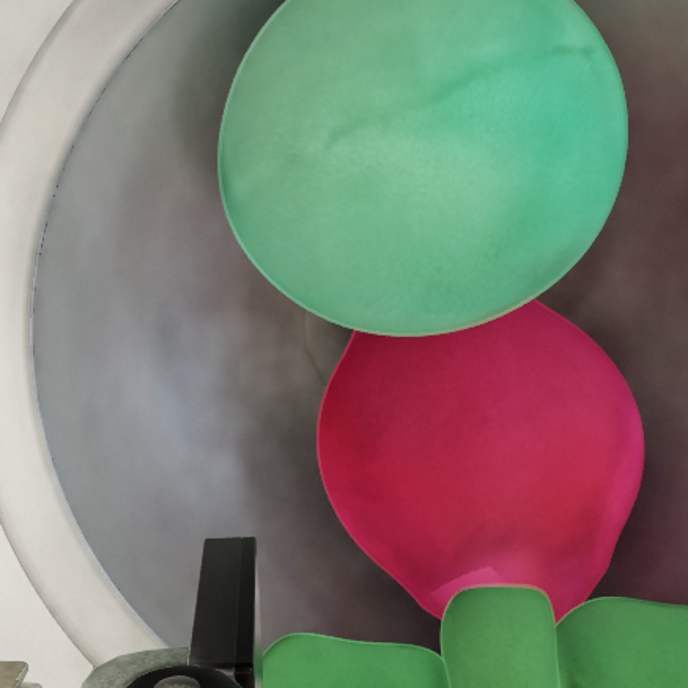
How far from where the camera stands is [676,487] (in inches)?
9.40

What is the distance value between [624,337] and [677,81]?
0.054 metres

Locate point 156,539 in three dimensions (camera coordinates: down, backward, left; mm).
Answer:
(36, -217, 35)

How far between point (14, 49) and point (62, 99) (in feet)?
0.035

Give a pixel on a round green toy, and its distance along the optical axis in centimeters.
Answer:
(424, 96), 17.4 centimeters

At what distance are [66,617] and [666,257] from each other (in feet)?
0.453

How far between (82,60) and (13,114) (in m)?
0.014

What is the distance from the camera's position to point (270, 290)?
0.821ft

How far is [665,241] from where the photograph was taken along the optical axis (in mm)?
244

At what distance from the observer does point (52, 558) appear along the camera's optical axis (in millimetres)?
189

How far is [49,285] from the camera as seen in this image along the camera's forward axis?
0.642 ft

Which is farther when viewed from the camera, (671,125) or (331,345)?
(331,345)

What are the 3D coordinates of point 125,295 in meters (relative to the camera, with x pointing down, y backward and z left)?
(-0.009, -0.223, 0.041)

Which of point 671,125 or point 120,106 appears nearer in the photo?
point 120,106

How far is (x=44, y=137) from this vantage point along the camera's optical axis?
18.3 cm

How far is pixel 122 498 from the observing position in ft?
0.699

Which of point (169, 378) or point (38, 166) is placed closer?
point (38, 166)

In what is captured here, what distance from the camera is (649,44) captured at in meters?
0.222
